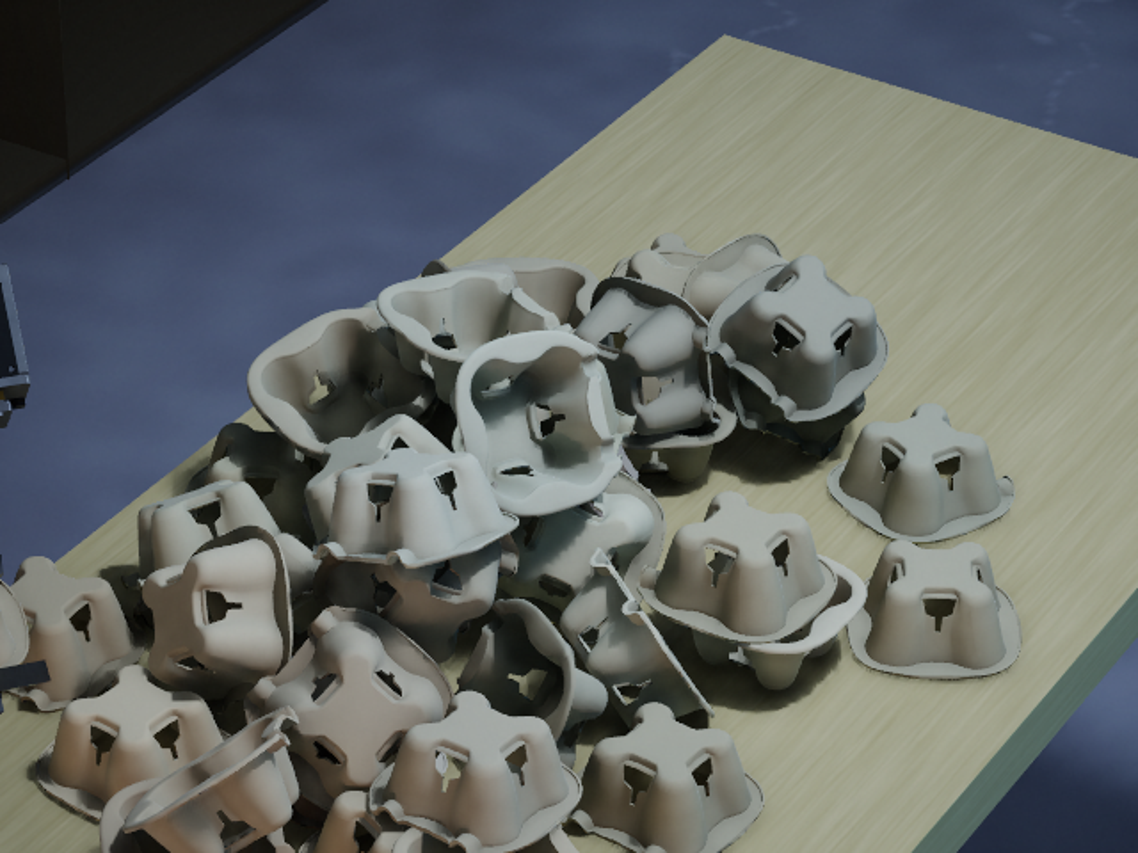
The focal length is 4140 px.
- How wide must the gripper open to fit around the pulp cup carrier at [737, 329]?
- 11 cm
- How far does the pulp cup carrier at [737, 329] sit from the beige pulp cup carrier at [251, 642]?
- 44 cm
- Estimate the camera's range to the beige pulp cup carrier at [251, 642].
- 242 cm
